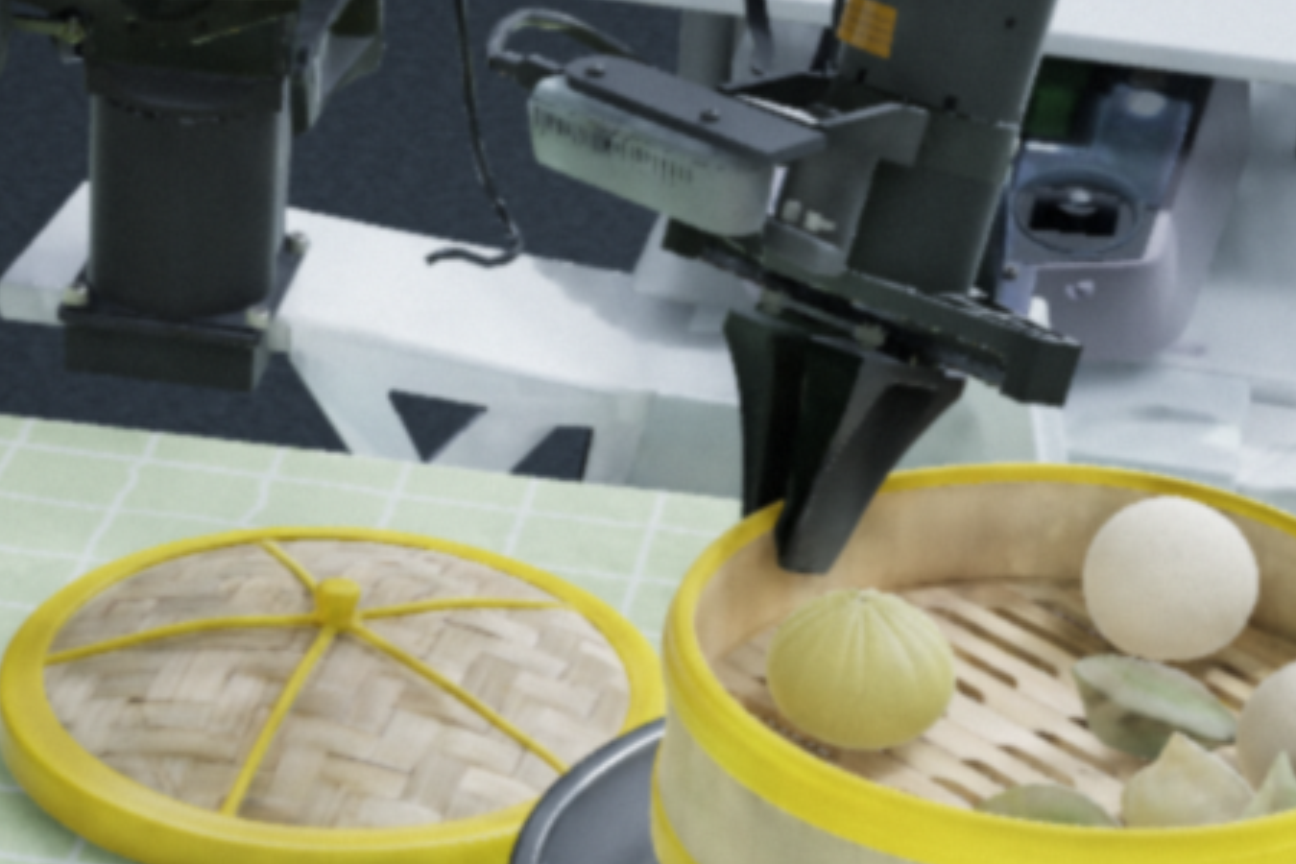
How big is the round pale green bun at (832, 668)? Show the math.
Real size ≈ 5.2 cm
Endpoints: (766, 668), (955, 668)
Size in pixels = 955 - 766 = 189 px
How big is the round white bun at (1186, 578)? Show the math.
Real size ≈ 5.0 cm
Endpoints: (1082, 578), (1258, 578)
Size in pixels = 1258 - 1082 = 176 px
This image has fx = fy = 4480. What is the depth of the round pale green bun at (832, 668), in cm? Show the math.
Distance = focal length × real size / size in pixels = 4480 × 5.2 / 189 = 123.3 cm
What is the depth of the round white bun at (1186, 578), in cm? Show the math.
Distance = focal length × real size / size in pixels = 4480 × 5.0 / 176 = 127.3 cm
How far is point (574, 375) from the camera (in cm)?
183.6
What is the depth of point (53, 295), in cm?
171.3
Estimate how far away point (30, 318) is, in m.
1.720
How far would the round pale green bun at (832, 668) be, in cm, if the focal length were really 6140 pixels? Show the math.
Distance = focal length × real size / size in pixels = 6140 × 5.2 / 189 = 168.9 cm
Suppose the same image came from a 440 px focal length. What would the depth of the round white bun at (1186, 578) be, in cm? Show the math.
Distance = focal length × real size / size in pixels = 440 × 5.0 / 176 = 12.5 cm
